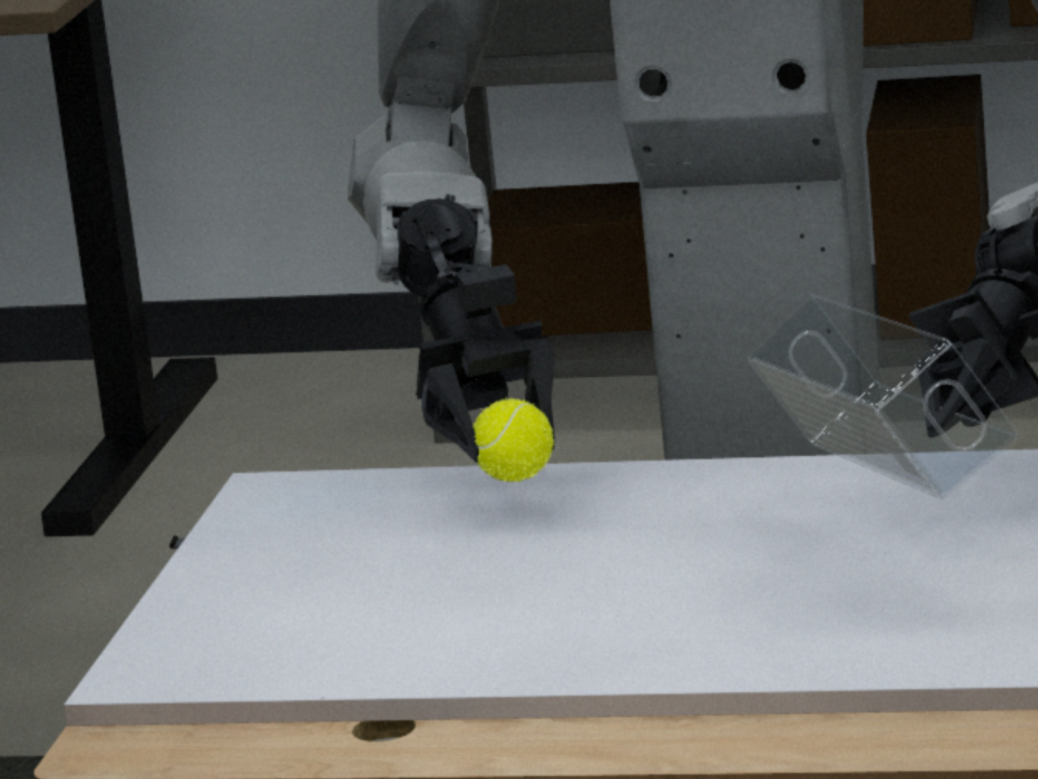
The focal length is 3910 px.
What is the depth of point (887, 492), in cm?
317.5
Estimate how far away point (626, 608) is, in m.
2.99
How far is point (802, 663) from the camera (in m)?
2.85
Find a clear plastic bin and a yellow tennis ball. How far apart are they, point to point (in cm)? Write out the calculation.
Clear plastic bin: at (820, 350), depth: about 295.3 cm
Yellow tennis ball: at (508, 438), depth: about 310.8 cm
Gap across the image: about 24.8 cm
Depth gap = 310.8 - 295.3 = 15.5 cm
Total distance = sqrt(gap across the image^2 + depth gap^2) = sqrt(24.8^2 + 15.5^2) = 29.2 cm
